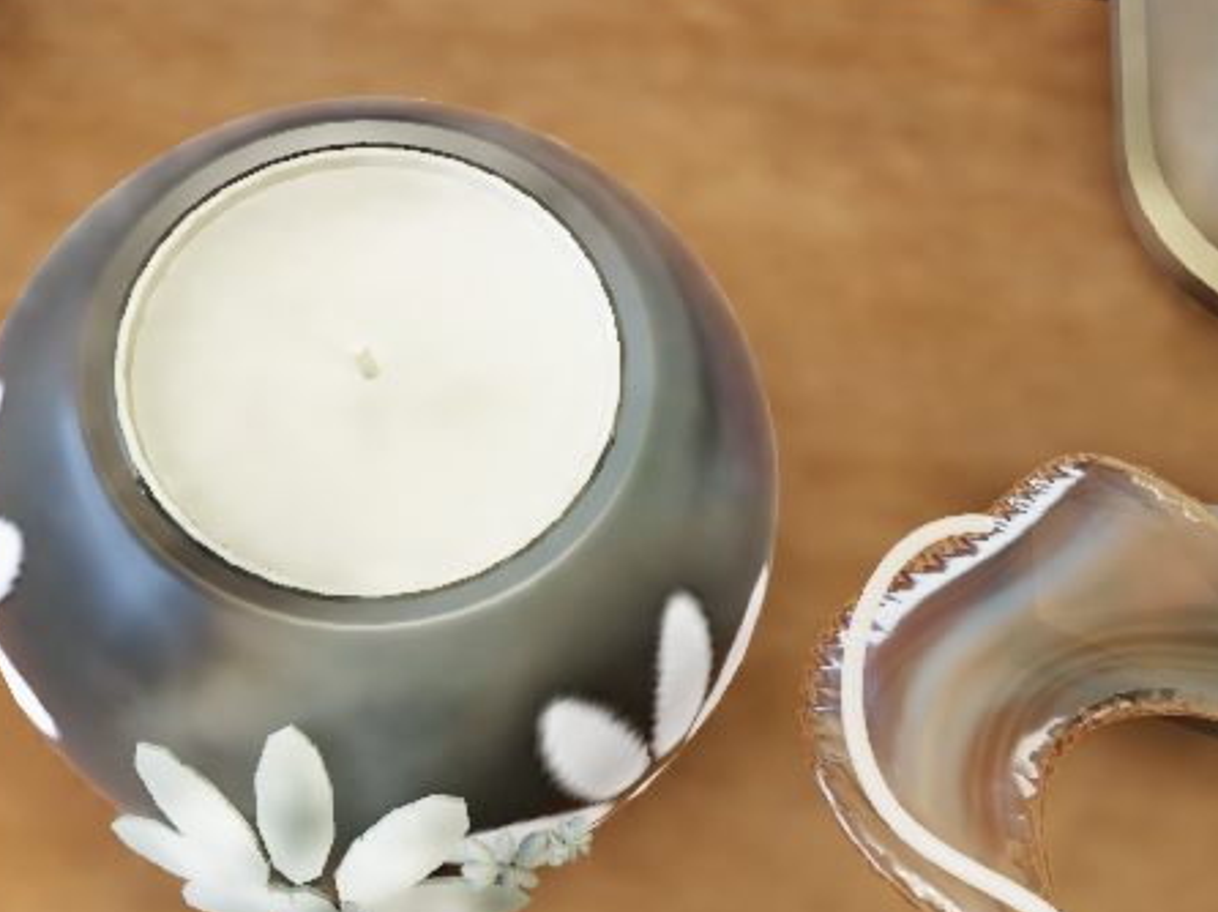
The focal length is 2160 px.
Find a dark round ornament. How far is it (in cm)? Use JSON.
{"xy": [187, 667], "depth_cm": 14.9}
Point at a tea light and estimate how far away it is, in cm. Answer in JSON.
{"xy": [427, 408], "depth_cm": 15.6}
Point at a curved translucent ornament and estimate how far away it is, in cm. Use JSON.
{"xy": [1131, 585], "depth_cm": 18.6}
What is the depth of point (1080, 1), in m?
0.246
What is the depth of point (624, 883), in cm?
19.8
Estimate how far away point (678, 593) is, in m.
0.158
